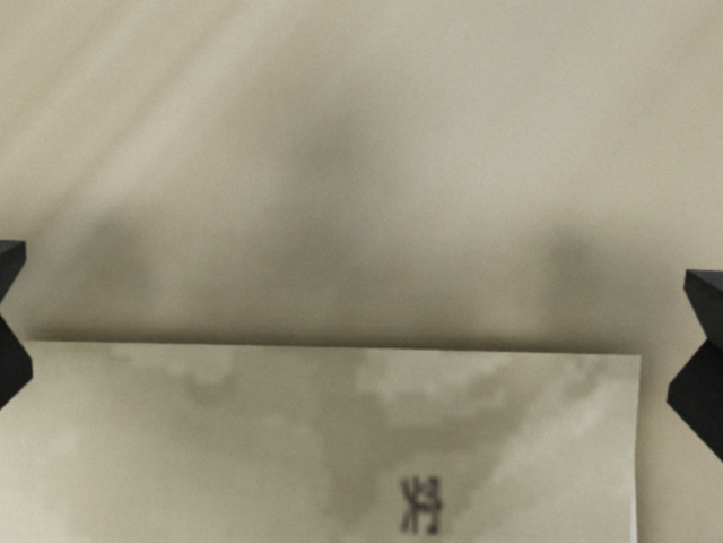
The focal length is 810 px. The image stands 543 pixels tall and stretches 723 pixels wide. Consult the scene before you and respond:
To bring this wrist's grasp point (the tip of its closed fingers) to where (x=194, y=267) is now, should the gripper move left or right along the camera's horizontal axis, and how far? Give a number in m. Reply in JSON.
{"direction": "left", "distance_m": 0.038}

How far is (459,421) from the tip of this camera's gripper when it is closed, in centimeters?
5.2

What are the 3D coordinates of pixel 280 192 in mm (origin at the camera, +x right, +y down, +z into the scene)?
(-19, -19, 193)

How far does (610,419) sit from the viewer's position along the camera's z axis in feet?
0.557

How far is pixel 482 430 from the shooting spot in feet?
0.558

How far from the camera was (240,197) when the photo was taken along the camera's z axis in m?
0.193

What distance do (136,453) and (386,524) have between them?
0.054 metres

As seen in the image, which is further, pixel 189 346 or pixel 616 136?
pixel 616 136

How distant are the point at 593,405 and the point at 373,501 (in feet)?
0.165

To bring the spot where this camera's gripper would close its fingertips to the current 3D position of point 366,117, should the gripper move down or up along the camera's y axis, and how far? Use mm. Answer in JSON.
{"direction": "up", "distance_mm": 40}

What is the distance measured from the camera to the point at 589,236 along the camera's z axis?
0.635 feet

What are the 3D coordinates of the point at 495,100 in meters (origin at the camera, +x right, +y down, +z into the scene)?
(0.033, -0.042, 0.197)

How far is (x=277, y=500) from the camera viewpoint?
0.167 m

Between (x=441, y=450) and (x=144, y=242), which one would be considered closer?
(x=441, y=450)

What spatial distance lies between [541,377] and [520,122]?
2.51 inches

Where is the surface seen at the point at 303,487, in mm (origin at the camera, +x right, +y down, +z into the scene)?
(-12, 45, 168)

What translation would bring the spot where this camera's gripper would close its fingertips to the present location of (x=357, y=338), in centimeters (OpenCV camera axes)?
(0.0, 1.3, 5.6)

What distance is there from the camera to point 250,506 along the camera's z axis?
16.7 centimetres

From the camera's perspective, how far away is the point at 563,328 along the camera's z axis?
190mm

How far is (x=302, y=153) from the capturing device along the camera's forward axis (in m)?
0.194

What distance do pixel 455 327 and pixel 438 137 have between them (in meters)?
0.046

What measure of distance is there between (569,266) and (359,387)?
60mm

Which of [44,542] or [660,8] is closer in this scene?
[44,542]

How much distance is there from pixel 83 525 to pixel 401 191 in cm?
10.1

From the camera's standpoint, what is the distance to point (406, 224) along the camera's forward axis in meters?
0.193
